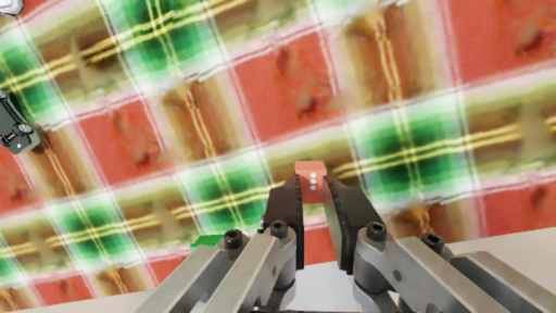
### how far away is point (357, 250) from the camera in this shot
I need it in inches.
2.6 inches

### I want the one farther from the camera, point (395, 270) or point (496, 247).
point (496, 247)

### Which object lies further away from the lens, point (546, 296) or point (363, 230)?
point (363, 230)

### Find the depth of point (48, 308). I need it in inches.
40.3 inches

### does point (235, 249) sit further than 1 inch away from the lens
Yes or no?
yes

